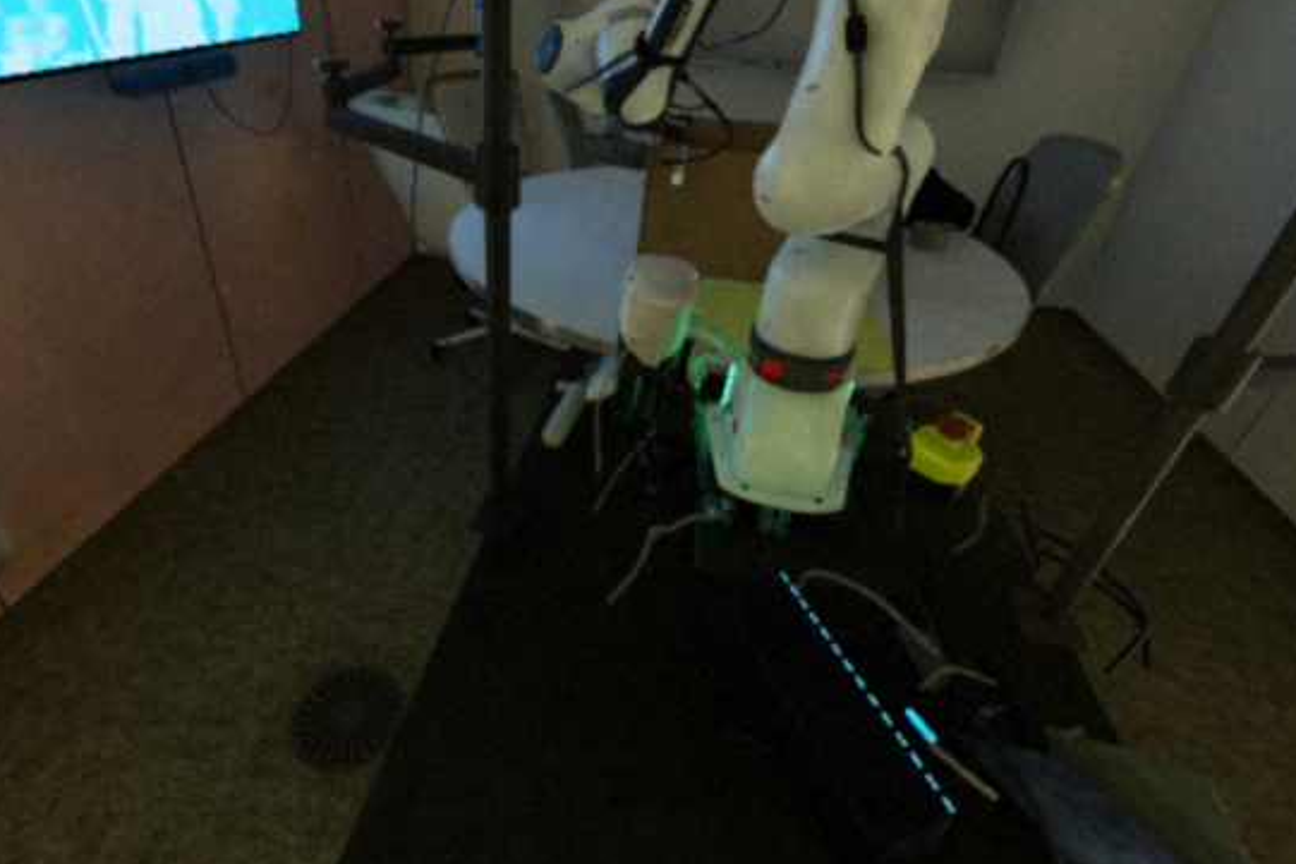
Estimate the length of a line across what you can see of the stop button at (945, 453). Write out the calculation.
Physical span ≈ 10.8 cm
Edge pixels: (939, 499), (952, 414)
Span in pixels = √((952 − 939)² + (499 − 414)²) = 86 px
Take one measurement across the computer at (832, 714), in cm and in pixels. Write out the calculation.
Physical span ≈ 8.6 cm
Edge pixels: (776, 747), (869, 694)
Span in pixels = √((869 − 776)² + (747 − 694)²) = 107 px
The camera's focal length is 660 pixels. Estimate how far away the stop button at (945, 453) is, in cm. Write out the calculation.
Depth = focal length × physical span / span in pixels = 660 × 10.8 / 86 = 82.9 cm
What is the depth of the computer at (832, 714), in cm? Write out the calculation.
Depth = focal length × physical span / span in pixels = 660 × 8.6 / 107 = 53.0 cm
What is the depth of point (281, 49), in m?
2.156
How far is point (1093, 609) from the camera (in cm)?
164.4
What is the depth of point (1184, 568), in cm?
177.5
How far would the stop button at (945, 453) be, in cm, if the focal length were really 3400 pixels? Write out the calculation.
Depth = focal length × physical span / span in pixels = 3400 × 10.8 / 86 = 427.0 cm
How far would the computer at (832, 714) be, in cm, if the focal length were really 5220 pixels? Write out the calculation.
Depth = focal length × physical span / span in pixels = 5220 × 8.6 / 107 = 419.6 cm
